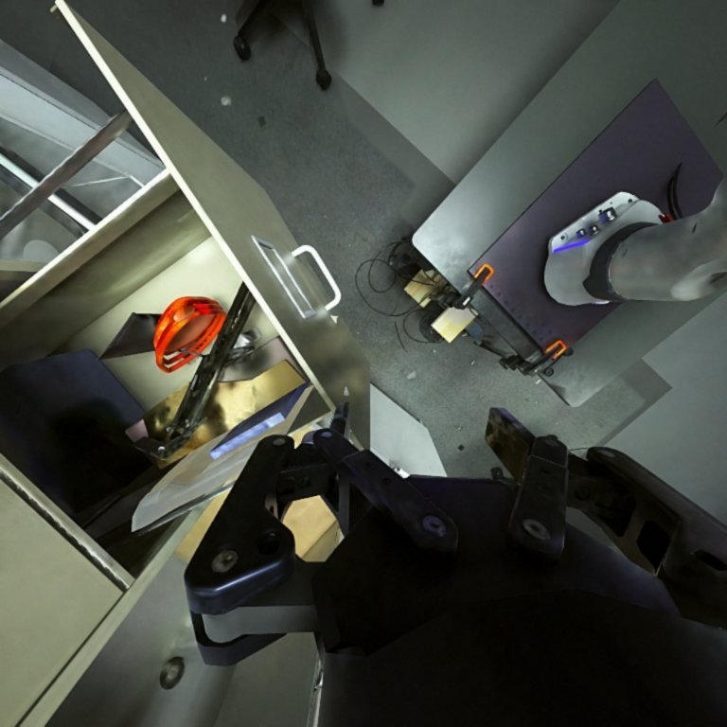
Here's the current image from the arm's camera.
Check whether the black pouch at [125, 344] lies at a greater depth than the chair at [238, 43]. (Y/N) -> N
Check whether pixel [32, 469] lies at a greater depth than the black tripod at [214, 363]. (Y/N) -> Y
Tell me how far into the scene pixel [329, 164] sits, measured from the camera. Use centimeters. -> 130.5 cm
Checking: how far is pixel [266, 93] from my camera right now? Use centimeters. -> 123.5 cm
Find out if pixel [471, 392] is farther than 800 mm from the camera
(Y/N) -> Y
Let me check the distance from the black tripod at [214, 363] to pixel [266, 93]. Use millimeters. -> 1541 mm
